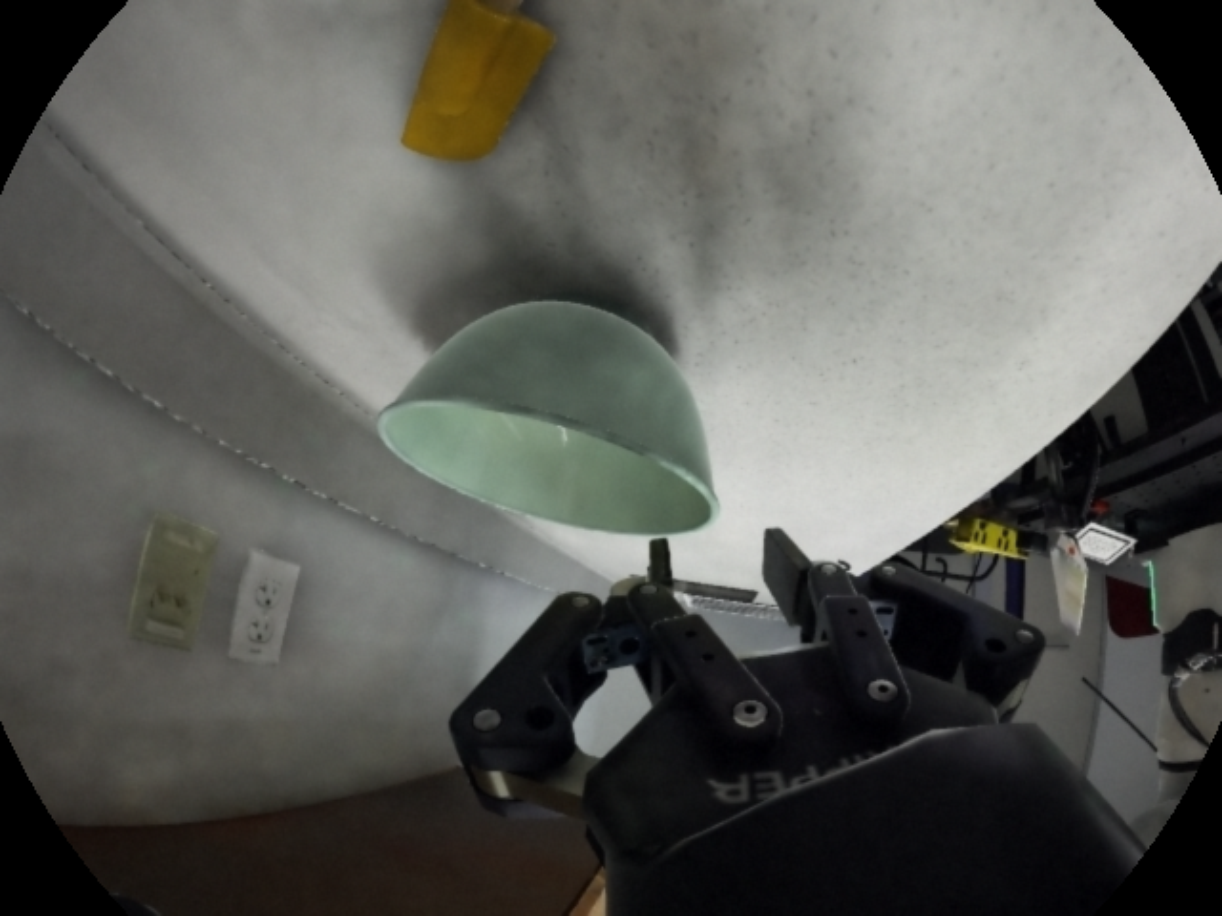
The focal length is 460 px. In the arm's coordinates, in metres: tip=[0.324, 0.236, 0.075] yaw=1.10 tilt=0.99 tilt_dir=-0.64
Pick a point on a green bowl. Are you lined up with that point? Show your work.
Green bowl: at (571, 432)
Going straight down, the gripper lands at: (740, 324)
Offset right in the picture ≈ -0.087 m
Offset up in the picture ≈ -0.092 m
Picture right, in the arm's axes = (cos(yaw), sin(yaw)) = (cos(1.10), sin(1.10)) = (0.454, 0.891)
Picture up, in the arm's axes = (-sin(yaw), cos(yaw)) = (-0.891, 0.454)
Move = offset right · picture right + offset up · picture up = -0.087 · (0.454, 0.891) + (-0.092) · (-0.891, 0.454) = (0.042, -0.119) m
New position = tip + move = (0.324, 0.236) + (0.042, -0.119) = (0.366, 0.117) m
Distance to move = √(0.042² + (-0.119)²) = 0.126 m
Lined up (within 0.02 m)? 0.126 ≥ 0.02, so no
